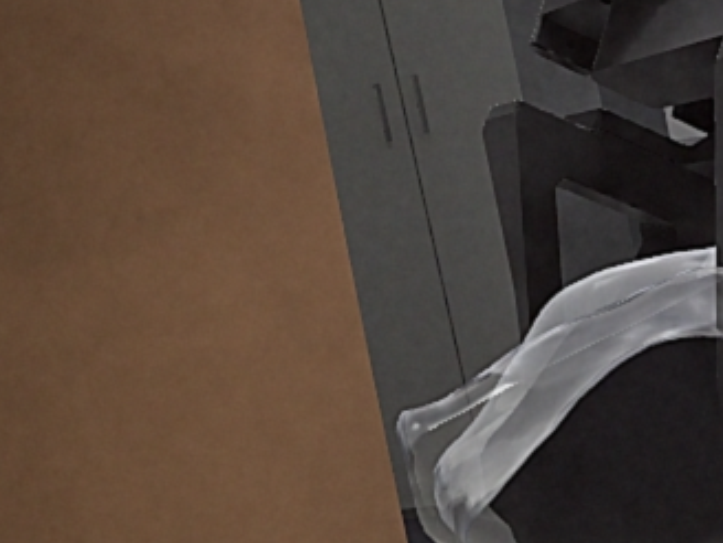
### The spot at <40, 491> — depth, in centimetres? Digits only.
12.3

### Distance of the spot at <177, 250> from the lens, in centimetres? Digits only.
14.8

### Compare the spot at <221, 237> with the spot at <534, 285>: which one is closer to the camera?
spot at <221, 237>

